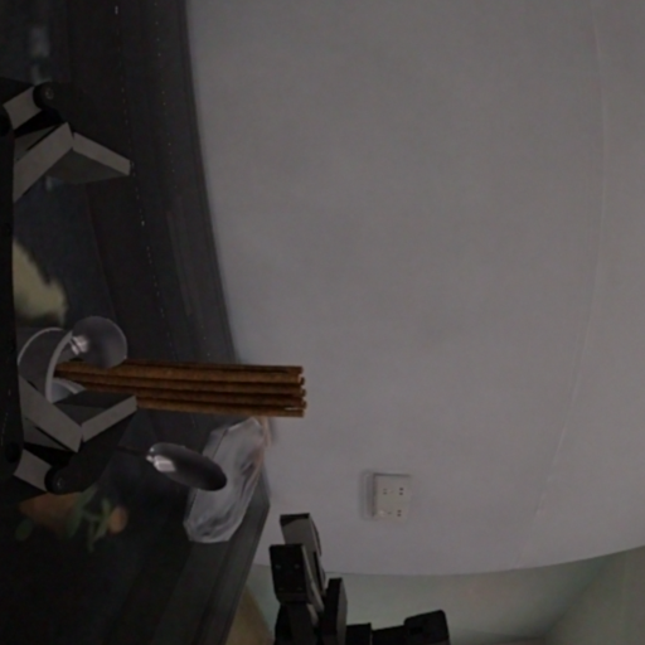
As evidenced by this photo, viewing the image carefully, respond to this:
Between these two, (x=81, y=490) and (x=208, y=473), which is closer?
(x=81, y=490)

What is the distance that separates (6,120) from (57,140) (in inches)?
1.41

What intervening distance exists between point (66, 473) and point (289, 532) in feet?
0.857

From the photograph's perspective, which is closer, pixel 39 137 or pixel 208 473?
pixel 39 137

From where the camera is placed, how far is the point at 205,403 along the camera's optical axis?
0.731 ft

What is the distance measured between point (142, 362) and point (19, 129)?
157 mm

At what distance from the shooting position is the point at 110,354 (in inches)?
8.10

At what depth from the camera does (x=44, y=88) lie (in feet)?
0.265

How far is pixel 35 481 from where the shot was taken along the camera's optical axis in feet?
0.287

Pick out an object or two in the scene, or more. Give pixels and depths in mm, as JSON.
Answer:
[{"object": "thin wooden stick", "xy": [153, 401], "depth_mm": 226}, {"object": "metal spoon", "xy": [213, 475], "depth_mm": 232}]

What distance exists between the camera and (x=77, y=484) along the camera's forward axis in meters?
0.102

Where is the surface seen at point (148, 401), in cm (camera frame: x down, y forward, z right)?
(4.9, 22.7, -10.6)

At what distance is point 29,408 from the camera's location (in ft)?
0.277

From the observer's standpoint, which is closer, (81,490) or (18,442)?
(18,442)

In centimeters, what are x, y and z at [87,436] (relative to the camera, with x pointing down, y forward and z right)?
(3.7, 11.0, -7.4)

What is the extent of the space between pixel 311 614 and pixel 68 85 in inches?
14.51

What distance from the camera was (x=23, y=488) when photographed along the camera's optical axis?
3.25 inches

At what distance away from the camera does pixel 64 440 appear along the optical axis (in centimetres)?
9.8
